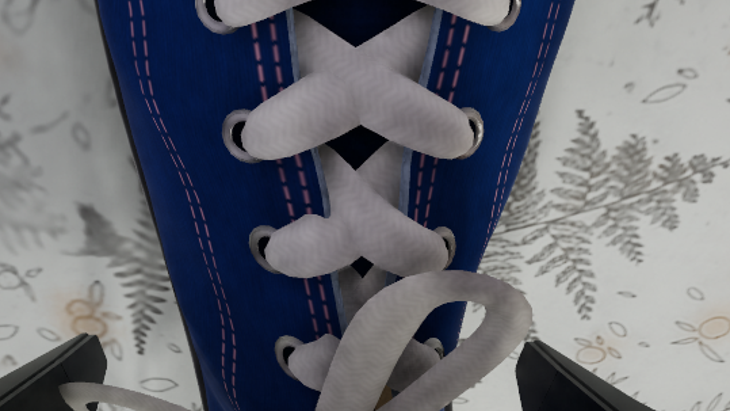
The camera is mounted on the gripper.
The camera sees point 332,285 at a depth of 0.108 m.
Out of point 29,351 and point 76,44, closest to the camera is point 76,44.
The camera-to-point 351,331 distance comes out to 0.094 m.
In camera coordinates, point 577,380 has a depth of 0.121 m.
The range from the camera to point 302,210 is 0.106 m.
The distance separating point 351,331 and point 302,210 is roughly 0.021 m.
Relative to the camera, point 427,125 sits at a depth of 0.101 m.
